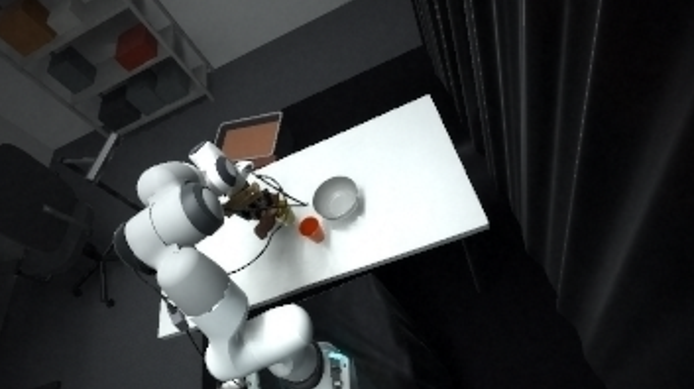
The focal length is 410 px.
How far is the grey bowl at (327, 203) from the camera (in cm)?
148.3
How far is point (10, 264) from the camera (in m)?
2.23
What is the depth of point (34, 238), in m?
2.21
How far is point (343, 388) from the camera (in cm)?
112.6
